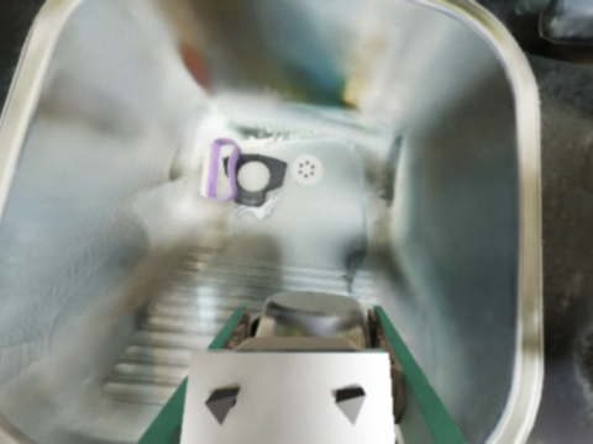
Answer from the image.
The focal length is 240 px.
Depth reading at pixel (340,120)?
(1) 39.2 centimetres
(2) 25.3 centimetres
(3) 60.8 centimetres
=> (1)
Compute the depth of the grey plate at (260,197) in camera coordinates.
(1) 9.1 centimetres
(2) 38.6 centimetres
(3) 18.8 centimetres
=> (2)
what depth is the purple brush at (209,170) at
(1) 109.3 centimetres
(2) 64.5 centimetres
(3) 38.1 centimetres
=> (3)
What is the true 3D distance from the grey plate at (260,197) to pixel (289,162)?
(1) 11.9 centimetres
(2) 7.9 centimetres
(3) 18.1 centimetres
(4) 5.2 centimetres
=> (2)
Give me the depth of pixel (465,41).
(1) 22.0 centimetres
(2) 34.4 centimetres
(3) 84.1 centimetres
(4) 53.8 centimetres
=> (1)
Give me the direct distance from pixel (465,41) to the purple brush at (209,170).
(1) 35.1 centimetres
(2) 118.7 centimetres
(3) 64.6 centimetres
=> (1)
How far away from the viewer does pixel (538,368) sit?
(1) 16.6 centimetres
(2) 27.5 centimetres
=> (1)
